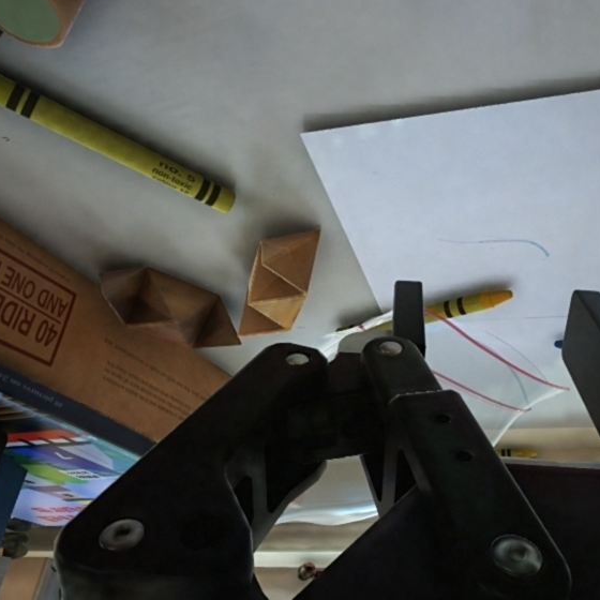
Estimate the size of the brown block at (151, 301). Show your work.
Actual span ≈ 6.0 cm
Opposite edges: (100, 284), (235, 330)
Span in the image = √((235 - 100)² + (330 - 284)²) = 143 px
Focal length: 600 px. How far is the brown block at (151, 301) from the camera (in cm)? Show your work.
Depth = focal length × actual span / span in the image = 600 × 6.0 / 143 = 25.2 cm
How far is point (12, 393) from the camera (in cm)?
22.9
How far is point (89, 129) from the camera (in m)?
0.189
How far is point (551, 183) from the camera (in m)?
0.205
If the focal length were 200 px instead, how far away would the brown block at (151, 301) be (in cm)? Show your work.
Depth = focal length × actual span / span in the image = 200 × 6.0 / 143 = 8.4 cm
